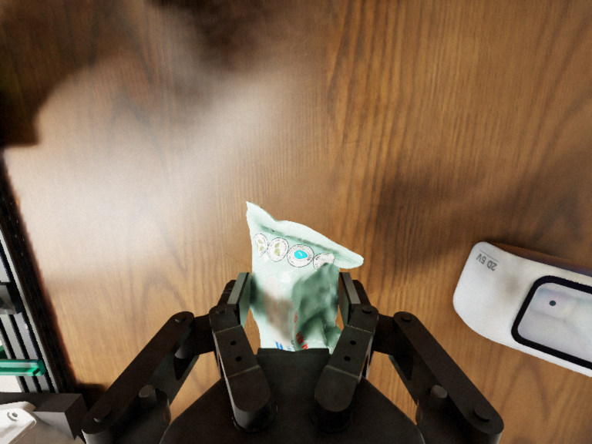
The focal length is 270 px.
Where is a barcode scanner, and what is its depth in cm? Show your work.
Location: (521, 290)
Edges: (517, 349), (551, 255)
Size in pixels = √((551 − 517)² + (349 − 255)²) = 100 px
Physical size ≈ 9.7 cm
Distance = focal length × physical size / size in pixels = 270 × 9.7 / 100 = 26.2 cm
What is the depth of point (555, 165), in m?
0.275
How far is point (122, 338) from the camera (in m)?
0.377
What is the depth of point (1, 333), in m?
0.364
